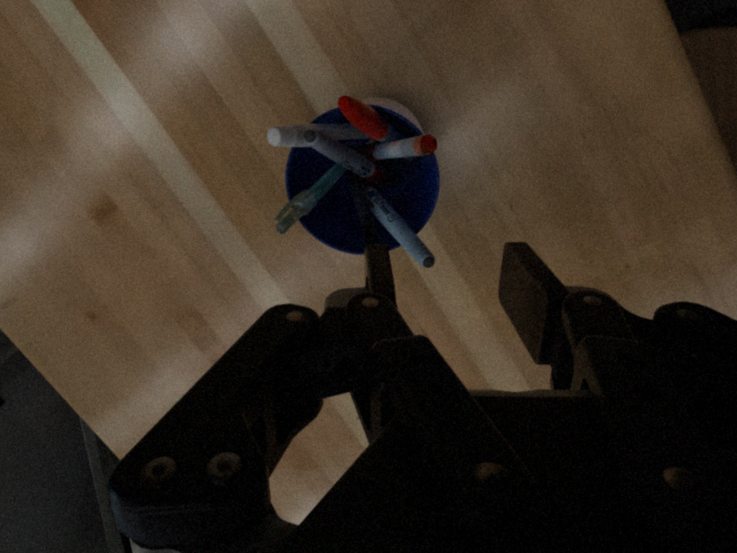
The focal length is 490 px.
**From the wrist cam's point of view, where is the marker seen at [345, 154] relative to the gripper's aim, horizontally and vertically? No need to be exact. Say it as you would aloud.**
left by three centimetres / up by two centimetres

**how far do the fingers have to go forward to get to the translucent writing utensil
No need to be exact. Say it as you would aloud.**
ten centimetres

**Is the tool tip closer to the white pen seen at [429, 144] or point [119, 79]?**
the white pen seen at [429, 144]

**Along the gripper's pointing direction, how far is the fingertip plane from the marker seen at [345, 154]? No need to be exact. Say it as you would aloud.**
ten centimetres

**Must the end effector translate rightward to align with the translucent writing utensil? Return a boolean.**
false

